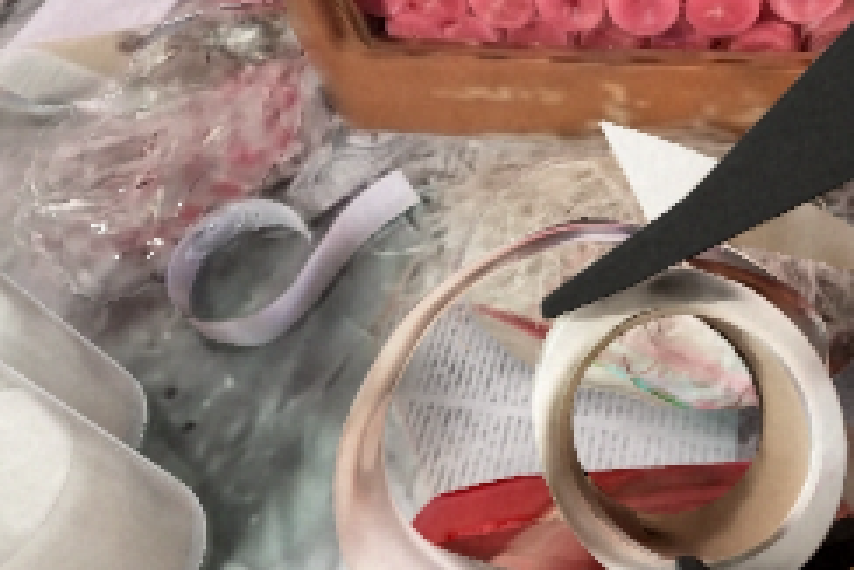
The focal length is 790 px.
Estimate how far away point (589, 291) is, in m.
0.125
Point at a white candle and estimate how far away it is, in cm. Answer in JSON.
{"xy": [54, 494], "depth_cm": 26.8}
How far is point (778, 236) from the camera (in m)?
0.146
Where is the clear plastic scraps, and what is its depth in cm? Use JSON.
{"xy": [155, 169], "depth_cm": 44.8}
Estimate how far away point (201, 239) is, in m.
0.441
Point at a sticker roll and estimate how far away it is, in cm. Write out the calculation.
Position in the image: (796, 410)
Opposite edges: (560, 509), (829, 364)
Apparent size = sqrt((829 - 560)^2 + (509 - 364)^2) = 306 px
Actual size ≈ 5.1 cm
Depth = focal length * actual size / apparent size = 790 * 5.1 / 306 = 13.2 cm
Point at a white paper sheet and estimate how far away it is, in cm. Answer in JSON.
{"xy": [103, 15], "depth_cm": 59.2}
